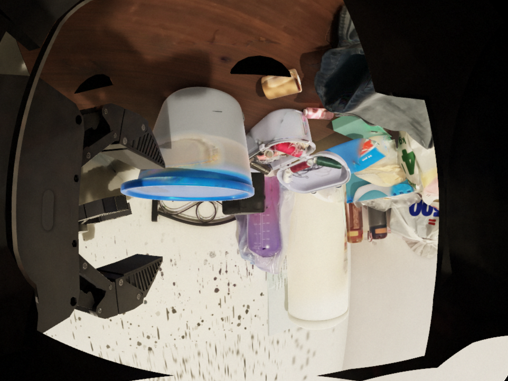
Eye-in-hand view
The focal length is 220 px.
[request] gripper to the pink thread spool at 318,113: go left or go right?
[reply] From what I can see, right.
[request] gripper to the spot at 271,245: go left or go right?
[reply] From what I can see, right.
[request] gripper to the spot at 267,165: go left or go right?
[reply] From what I can see, right.
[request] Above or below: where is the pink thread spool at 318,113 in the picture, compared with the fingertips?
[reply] The pink thread spool at 318,113 appears above the fingertips in the picture.
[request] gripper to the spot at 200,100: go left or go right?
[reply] From what I can see, right.
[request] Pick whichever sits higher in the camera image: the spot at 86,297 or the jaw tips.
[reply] In the camera image, the jaw tips appear higher than the spot at 86,297.
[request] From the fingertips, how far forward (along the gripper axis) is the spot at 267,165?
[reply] Roughly 31.0 centimetres.
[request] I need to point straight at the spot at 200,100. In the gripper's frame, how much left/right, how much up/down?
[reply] Shift 2.6 centimetres right and 14.9 centimetres up.
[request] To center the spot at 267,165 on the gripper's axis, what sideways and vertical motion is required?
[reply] Go 13.2 centimetres right and 11.1 centimetres up.
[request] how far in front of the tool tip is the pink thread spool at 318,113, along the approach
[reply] 13.8 centimetres forward.
